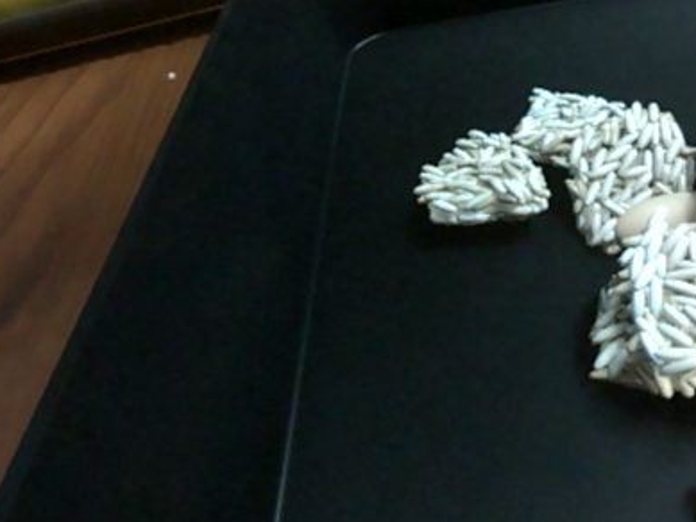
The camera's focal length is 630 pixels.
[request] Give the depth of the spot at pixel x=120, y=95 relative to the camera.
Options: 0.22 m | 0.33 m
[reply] 0.22 m
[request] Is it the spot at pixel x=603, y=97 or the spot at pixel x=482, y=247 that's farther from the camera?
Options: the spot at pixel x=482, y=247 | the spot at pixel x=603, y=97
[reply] the spot at pixel x=603, y=97
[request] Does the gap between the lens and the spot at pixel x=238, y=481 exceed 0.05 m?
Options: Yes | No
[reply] Yes
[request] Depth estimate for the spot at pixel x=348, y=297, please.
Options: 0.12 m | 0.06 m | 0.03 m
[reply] 0.12 m
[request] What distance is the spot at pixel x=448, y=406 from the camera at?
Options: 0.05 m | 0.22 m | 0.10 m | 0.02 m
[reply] 0.10 m
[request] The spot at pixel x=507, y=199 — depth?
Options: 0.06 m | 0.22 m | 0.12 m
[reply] 0.12 m
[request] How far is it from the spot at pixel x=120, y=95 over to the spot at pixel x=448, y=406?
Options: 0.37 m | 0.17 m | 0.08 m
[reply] 0.17 m
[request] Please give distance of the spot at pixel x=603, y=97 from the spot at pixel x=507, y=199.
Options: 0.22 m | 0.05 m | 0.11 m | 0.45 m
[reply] 0.05 m
